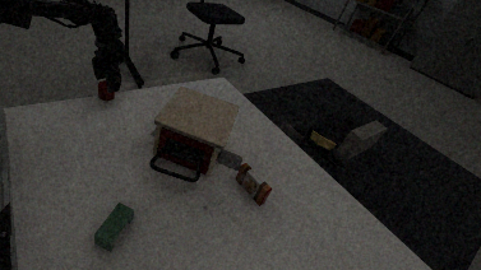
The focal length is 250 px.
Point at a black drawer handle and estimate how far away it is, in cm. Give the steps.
Pixel: (188, 152)
Endpoints: (158, 148), (207, 166)
Apparent span = √((207 - 158)² + (166 - 148)²) = 52 px
Real span ≈ 11.4 cm
Depth = focal length × real span / apparent span = 250 × 11.4 / 52 = 54.8 cm
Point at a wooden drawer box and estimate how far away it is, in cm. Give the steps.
Pixel: (189, 112)
Endpoints: (156, 115), (226, 141)
Apparent span = √((226 - 156)² + (141 - 115)²) = 75 px
Real span ≈ 15.2 cm
Depth = focal length × real span / apparent span = 250 × 15.2 / 75 = 50.7 cm
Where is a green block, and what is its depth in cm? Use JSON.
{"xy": [107, 228], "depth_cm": 38.0}
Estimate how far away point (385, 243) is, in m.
0.496
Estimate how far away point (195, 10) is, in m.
2.276
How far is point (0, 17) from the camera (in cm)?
22.9
